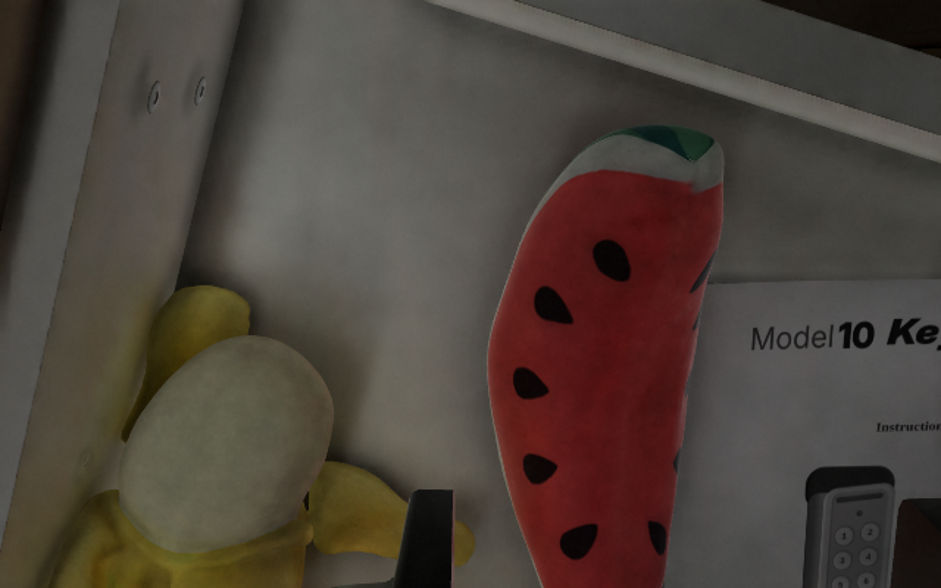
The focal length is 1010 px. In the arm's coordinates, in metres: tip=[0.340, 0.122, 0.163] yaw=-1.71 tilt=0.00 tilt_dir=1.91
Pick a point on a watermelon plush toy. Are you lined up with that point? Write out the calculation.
Watermelon plush toy: at (649, 250)
Spot straight below the gripper: (607, 389)
Offset right in the image ≈ 0.006 m
Offset up in the image ≈ 0.035 m
Image right, in the arm's axes = (cos(yaw), sin(yaw)) = (cos(-1.71), sin(-1.71)) = (-0.139, -0.990)
Image up, in the arm's axes = (-sin(yaw), cos(yaw)) = (0.990, -0.139)
Move = offset right × image right + offset up × image up = 0.006 × (-0.139, -0.990) + 0.035 × (0.990, -0.139) = (0.034, -0.011) m
Goal = tip + move = (0.340, 0.122) + (0.034, -0.011) = (0.374, 0.111) m
Distance to move = √(0.034² + (-0.011)²) = 0.036 m
Lined up (within 0.02 m)? 0.036 ≥ 0.02, so no
